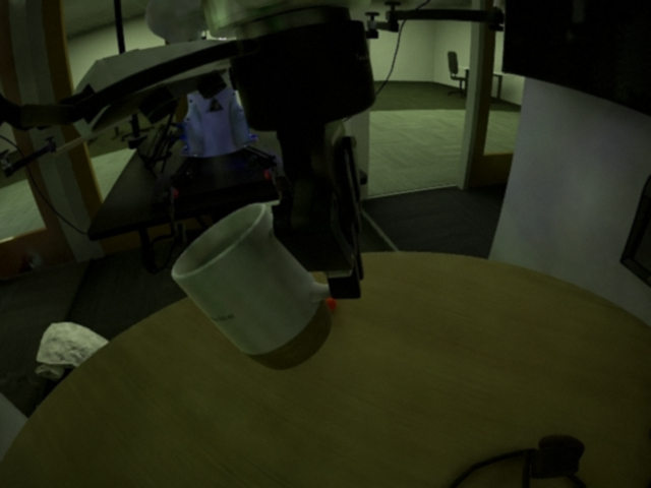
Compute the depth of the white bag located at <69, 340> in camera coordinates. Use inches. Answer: About 42.0 inches
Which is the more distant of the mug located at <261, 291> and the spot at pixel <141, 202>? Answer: The spot at pixel <141, 202>
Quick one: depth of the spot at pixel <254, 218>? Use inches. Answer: About 10.4 inches
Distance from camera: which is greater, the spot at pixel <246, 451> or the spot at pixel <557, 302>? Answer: The spot at pixel <557, 302>
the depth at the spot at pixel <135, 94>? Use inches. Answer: About 5.0 inches
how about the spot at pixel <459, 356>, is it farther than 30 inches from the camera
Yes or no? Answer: No
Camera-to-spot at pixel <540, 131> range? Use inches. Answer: About 25.5 inches
